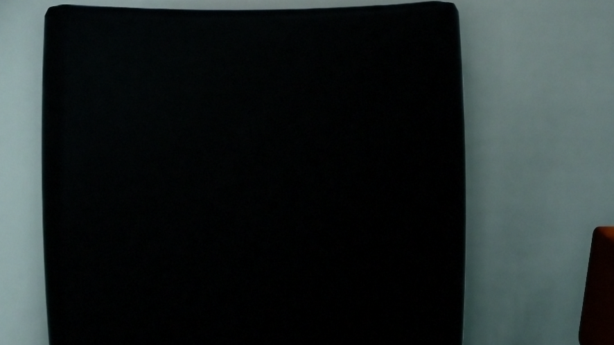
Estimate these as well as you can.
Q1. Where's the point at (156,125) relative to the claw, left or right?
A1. Left!

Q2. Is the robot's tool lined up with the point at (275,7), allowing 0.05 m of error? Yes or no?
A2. yes

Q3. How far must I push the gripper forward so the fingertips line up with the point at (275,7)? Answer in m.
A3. Approximately 0.046 m.

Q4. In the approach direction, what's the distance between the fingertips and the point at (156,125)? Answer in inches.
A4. 0.3 in along the approach axis.

